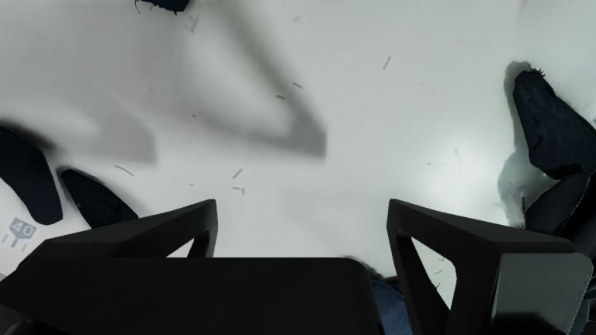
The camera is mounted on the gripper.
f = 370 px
If you stretched a string from the spot at 74,198 straight to the spot at 265,308, how long would it be, in cm? Answer in JSON.
Answer: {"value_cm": 15.0}
How far into the scene is the spot at 171,274, counting from the camera, in cm? Answer in JSON.
Answer: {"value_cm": 7.0}
how far away is the spot at 265,308 from the camera in this shot
Measure in cm. Answer in JSON.
Answer: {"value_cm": 6.3}
How far off is the spot at 74,198 from whoever took this picture, in cm? Answer in JSON.
Answer: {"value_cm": 17.4}
please estimate depth for the spot at 493,302
Measure in cm. Answer in JSON.
Answer: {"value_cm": 7.9}
Looking at this photo, what's the depth of the spot at 549,326, in cm? Answer in JSON.
Answer: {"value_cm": 8.2}
Distance of the spot at 102,264 from the lens, in cm? Answer in JSON.
Answer: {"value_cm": 7.1}
Range to the spot at 107,246, in cm? Answer in JSON.
Answer: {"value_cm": 7.6}
